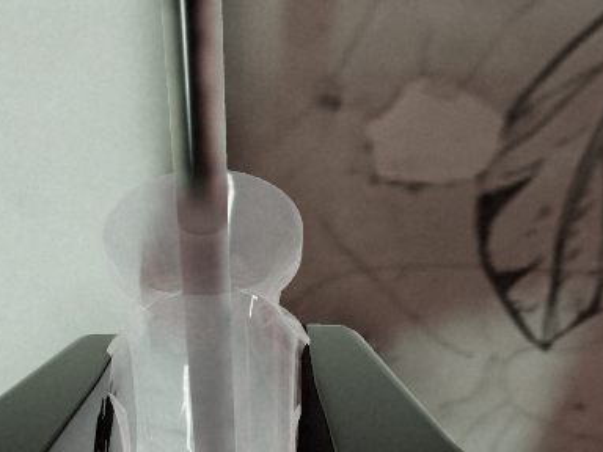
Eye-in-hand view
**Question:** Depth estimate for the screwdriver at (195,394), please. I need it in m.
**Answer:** Roughly 0.075 m.

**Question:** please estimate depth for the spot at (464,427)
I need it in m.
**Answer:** About 0.113 m from the camera.

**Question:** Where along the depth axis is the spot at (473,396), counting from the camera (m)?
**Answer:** 0.109 m.

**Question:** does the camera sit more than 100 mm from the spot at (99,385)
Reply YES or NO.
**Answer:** NO

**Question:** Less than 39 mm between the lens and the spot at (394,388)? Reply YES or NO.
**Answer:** NO

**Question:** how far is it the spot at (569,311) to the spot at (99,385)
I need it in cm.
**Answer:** ~5.2 cm

